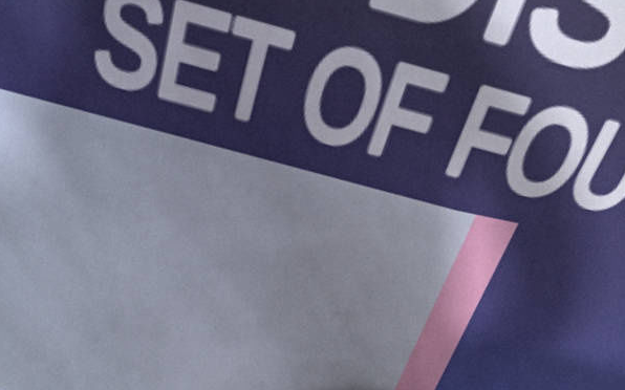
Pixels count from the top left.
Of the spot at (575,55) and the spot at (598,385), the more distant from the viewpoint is the spot at (598,385).
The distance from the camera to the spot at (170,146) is 8.2 centimeters.
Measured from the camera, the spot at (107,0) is 7.5 centimeters away.
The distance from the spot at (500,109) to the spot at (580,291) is 2.7 centimeters.
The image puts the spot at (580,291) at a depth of 8.9 centimeters.
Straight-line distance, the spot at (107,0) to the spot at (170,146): 1.7 centimeters.
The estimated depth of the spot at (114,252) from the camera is 8.9 centimeters.
